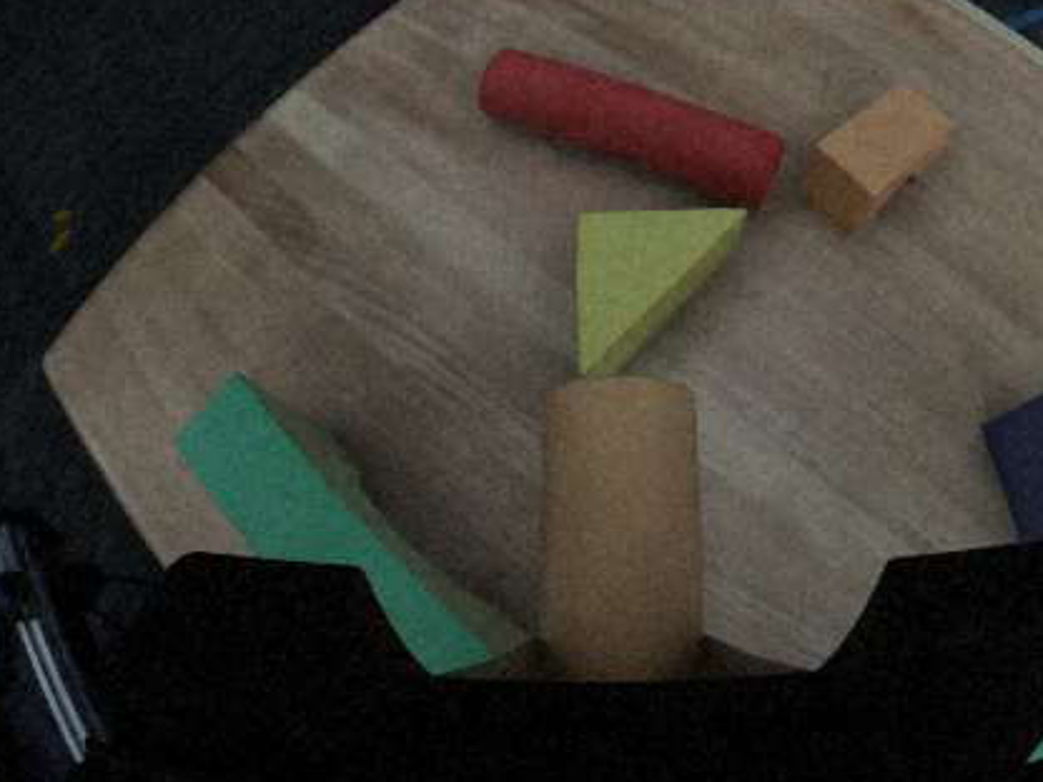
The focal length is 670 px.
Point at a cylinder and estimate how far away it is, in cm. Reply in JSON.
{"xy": [633, 452], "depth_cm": 14.3}
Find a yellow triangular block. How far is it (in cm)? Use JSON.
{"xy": [633, 274], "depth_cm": 26.5}
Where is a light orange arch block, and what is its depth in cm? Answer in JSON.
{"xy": [876, 164], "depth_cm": 28.2}
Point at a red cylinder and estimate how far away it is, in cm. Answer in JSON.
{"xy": [552, 101], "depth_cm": 30.5}
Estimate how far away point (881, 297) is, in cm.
30.3
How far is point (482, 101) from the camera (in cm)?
31.9
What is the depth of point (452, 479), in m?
0.280
